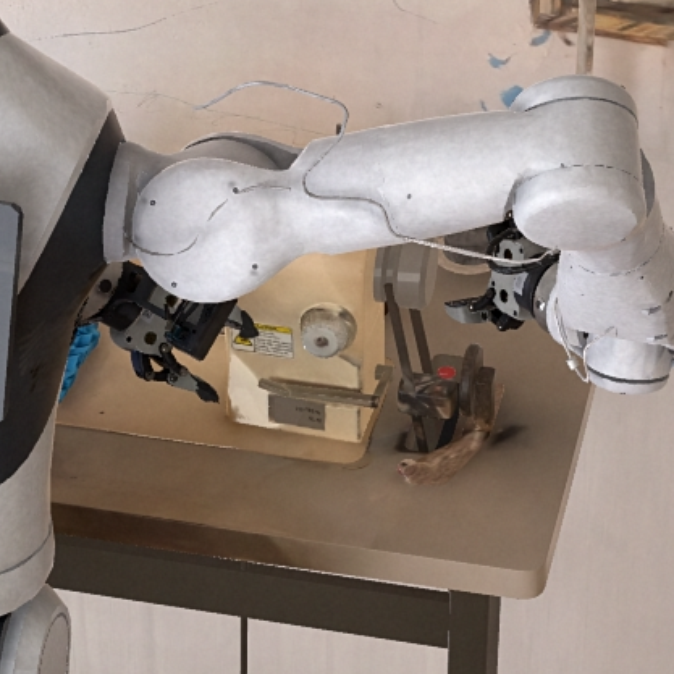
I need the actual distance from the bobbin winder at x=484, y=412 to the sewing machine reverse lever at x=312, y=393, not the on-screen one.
around 0.17 m
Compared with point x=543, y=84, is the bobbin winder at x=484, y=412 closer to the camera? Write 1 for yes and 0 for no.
0
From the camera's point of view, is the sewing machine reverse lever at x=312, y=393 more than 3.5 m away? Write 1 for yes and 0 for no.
0
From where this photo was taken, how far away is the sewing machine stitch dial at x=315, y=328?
around 2.68 m
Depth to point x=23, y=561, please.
around 2.42 m
